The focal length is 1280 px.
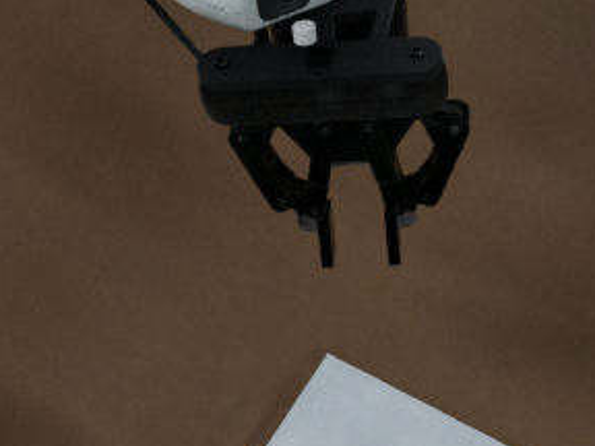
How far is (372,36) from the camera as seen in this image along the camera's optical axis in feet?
2.032

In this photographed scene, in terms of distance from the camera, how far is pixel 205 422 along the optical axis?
977 millimetres

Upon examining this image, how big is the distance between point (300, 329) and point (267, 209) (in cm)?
11.6

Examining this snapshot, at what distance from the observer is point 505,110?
108.8 centimetres

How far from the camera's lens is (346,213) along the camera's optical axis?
1.056 m

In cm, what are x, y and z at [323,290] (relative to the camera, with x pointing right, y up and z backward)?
(2.1, -5.4, -102.2)

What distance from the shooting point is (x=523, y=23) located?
44.59 inches

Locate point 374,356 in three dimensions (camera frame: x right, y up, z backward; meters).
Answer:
(0.060, -0.104, -0.986)

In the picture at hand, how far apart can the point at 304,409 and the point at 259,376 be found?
0.155ft

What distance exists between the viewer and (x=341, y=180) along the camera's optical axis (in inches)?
42.22

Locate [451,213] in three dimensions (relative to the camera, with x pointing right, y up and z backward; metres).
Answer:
(0.127, 0.008, -1.043)

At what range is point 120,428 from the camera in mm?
983

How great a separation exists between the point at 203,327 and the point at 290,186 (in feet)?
0.974

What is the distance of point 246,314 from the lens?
101.9cm

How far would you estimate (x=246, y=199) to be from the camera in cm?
107.5
